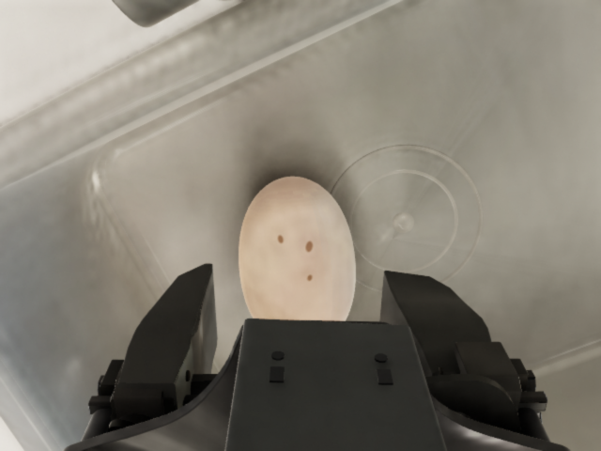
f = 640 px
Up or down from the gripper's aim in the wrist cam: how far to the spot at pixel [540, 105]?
up by 4.4 cm

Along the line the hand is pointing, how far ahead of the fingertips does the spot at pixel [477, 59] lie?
6.3 cm

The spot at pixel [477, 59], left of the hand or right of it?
right

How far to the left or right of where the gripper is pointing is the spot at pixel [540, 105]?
right by 8.2 cm

